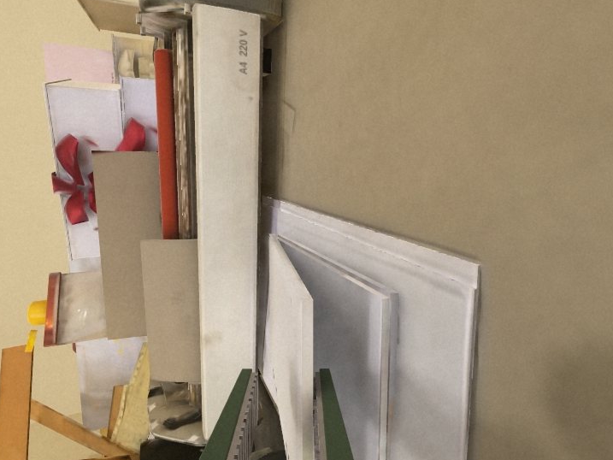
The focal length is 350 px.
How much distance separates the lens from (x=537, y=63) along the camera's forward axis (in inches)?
3.64

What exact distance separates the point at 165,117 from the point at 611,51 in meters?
0.295

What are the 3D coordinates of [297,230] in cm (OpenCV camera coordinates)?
(-0.7, 0.0, 25.1)

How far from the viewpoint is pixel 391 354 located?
152 millimetres

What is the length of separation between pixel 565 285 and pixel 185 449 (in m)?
0.488

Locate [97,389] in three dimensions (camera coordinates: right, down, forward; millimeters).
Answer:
(-311, 237, 527)

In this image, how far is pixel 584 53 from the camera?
8.2 cm

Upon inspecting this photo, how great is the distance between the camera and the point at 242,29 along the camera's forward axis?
236 mm

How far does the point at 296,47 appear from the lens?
0.240 metres

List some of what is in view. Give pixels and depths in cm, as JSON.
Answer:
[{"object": "white booklet", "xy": [297, 441], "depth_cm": 16.0}]

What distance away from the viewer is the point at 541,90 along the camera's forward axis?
92 millimetres

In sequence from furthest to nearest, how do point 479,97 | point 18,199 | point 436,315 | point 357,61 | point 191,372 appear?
point 18,199
point 191,372
point 357,61
point 436,315
point 479,97

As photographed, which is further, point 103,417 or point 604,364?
point 103,417

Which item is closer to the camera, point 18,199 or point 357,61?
point 357,61

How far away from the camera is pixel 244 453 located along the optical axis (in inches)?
5.03

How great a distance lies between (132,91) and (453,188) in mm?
389

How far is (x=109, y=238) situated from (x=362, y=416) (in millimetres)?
314

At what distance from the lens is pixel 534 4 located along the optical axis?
91 mm
